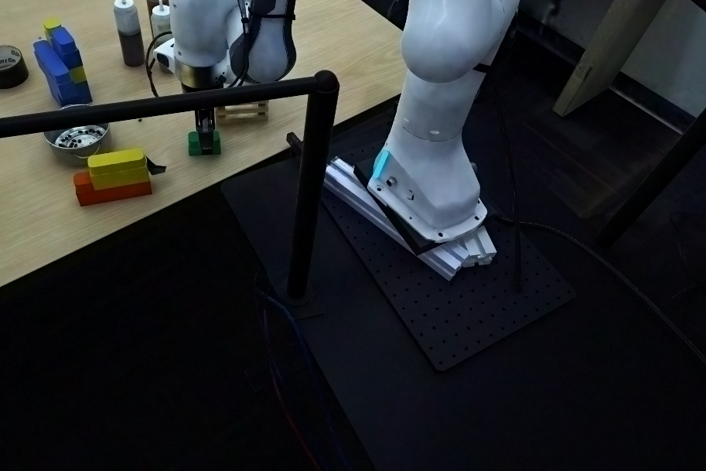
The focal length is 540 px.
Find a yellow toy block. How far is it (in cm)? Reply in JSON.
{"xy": [101, 165], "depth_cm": 92.1}
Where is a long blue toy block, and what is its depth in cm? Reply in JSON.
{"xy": [60, 81], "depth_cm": 104.3}
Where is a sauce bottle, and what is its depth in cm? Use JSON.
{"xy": [131, 51], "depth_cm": 120.7}
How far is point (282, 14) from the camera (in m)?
0.77
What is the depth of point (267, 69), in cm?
81.3
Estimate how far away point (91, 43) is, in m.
1.28
